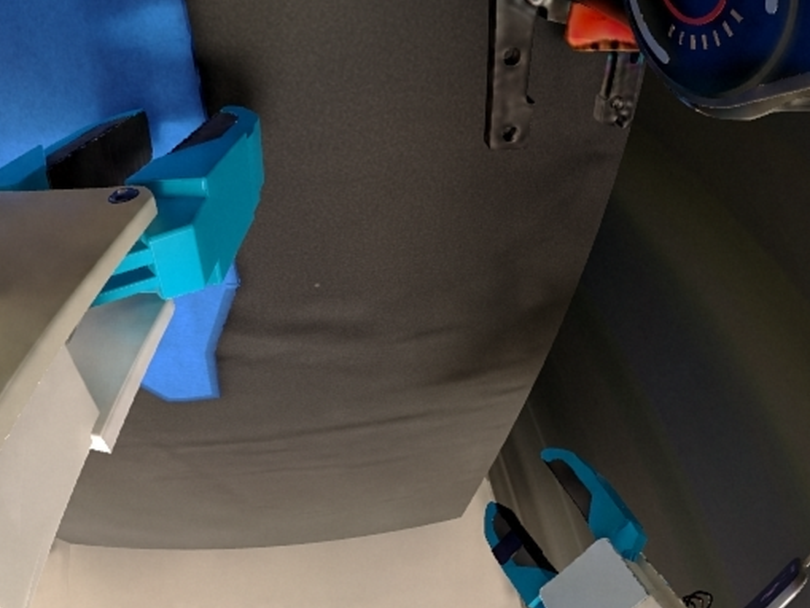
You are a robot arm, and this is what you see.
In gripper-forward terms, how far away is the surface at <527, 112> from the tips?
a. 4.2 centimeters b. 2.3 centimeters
a.
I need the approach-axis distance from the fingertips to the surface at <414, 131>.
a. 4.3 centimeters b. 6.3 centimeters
a.
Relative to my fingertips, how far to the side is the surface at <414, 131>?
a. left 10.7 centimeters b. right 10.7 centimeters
b.
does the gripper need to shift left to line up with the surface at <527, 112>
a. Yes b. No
b.
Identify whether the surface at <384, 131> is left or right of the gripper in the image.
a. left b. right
b.
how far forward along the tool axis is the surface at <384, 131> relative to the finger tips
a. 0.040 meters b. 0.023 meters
a.
